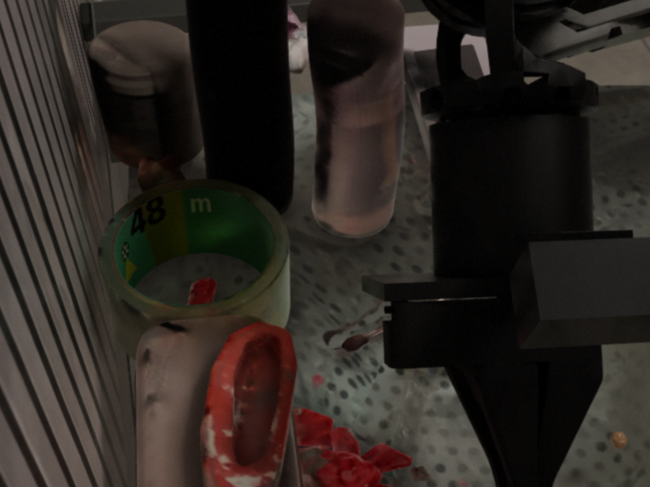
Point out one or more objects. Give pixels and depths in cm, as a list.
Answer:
- tape roll (169, 221): 53.9 cm
- plastic bottle (371, 151): 52.4 cm

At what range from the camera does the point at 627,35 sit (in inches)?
14.98

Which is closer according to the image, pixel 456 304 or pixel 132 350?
pixel 456 304

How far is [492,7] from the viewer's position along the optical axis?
1.079 feet

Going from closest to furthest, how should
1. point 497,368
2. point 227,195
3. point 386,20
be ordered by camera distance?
point 497,368 → point 386,20 → point 227,195

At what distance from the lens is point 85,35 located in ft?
2.346

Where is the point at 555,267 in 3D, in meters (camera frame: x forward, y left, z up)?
(0.275, -0.061, -0.006)

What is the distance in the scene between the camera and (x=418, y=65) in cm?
65.5

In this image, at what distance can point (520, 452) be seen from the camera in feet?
1.145

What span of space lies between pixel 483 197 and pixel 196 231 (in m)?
0.233

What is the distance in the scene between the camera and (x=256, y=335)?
0.438 metres

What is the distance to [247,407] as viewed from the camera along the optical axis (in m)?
0.423

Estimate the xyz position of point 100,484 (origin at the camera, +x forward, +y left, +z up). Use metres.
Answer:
(0.432, 0.091, -0.098)

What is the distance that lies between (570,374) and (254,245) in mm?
235

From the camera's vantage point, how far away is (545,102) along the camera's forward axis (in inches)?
13.40

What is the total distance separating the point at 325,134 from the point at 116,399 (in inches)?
6.78

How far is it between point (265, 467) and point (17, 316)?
0.394 ft
